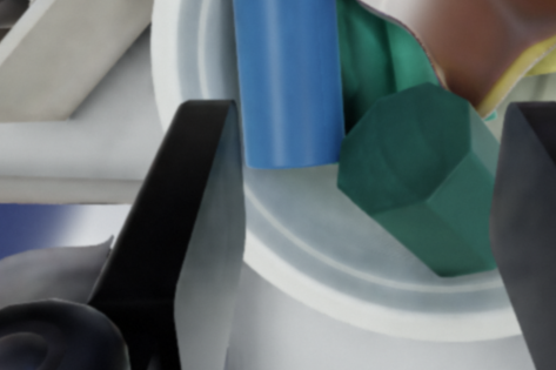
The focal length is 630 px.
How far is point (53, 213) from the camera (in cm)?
19.3
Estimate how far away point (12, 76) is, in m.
0.184
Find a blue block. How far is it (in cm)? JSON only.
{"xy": [266, 34], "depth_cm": 16.6}
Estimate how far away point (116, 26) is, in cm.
21.3
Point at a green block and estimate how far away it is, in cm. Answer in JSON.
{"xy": [426, 143], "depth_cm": 15.6}
